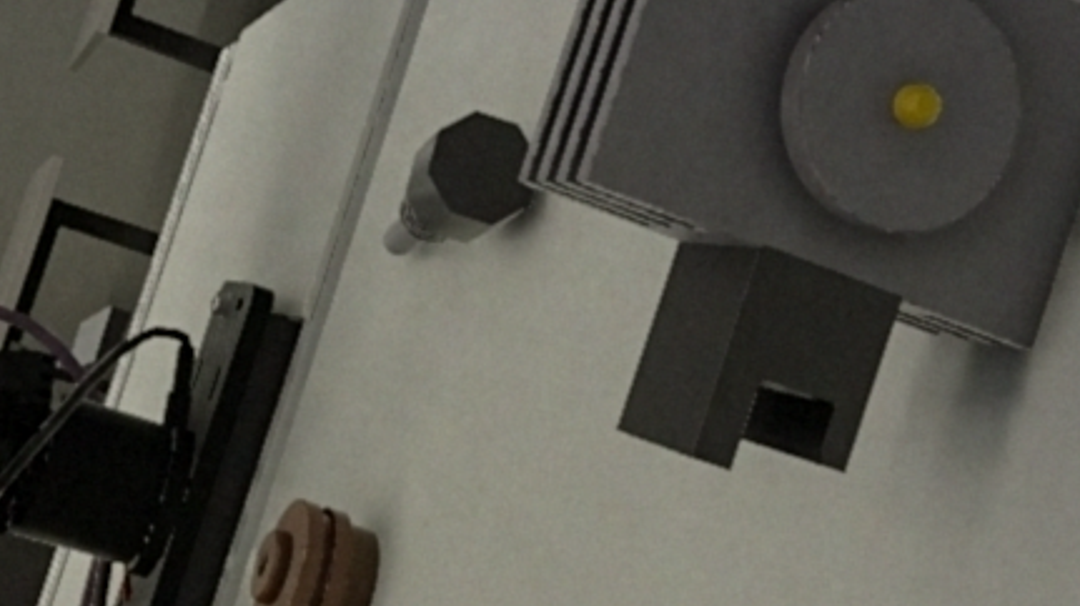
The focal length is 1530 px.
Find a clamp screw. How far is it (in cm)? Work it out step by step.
Position in the image: (469, 174)
Opposite edges: (428, 138), (478, 237)
Span in pixels = √((478 - 428)² + (237 - 138)²) = 111 px
Real span ≈ 3.3 cm
Depth = focal length · real span / span in pixels = 1530 · 3.3 / 111 = 45.5 cm
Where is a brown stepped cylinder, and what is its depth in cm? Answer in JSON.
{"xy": [324, 569], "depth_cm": 46.4}
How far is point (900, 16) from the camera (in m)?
0.217
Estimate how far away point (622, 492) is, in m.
0.341
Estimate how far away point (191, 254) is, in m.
0.941
